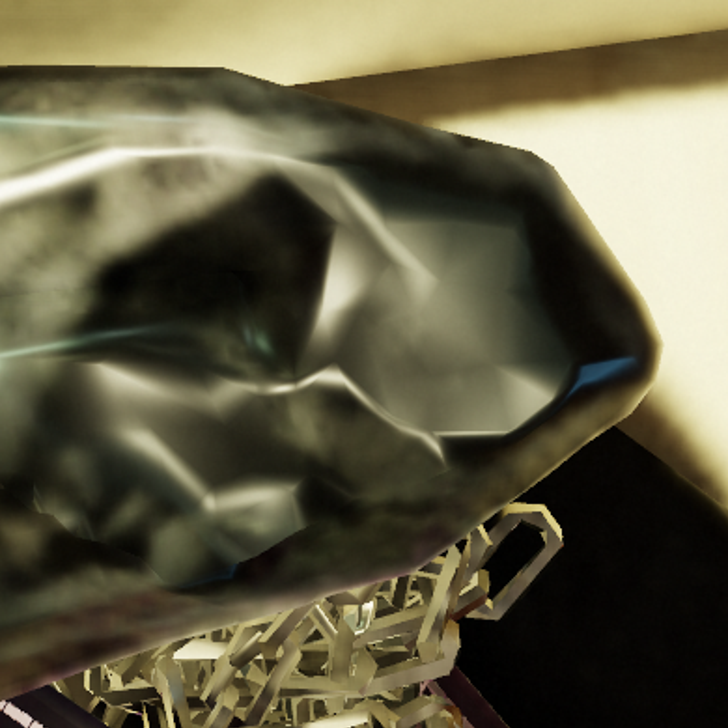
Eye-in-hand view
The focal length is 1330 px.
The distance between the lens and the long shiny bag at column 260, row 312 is 96 mm.
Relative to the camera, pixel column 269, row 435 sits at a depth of 95 mm.
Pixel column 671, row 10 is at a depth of 144 mm.
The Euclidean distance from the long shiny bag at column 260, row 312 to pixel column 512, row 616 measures 83 mm.
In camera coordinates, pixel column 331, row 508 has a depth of 96 mm.
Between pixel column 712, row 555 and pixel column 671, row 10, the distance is 67 mm.
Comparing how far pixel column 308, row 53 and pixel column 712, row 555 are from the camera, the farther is pixel column 712, row 555.
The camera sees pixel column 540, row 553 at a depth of 149 mm.
